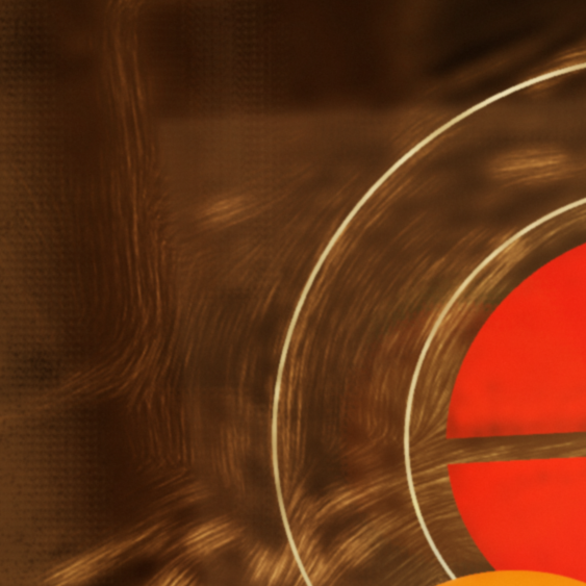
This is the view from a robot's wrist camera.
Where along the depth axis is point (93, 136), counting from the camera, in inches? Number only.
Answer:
6.7
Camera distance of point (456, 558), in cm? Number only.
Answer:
18.4
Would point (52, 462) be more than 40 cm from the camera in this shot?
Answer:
No
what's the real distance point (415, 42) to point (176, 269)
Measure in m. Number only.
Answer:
0.036
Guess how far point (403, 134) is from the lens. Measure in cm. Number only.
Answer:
16.9
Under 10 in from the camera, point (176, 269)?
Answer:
Yes
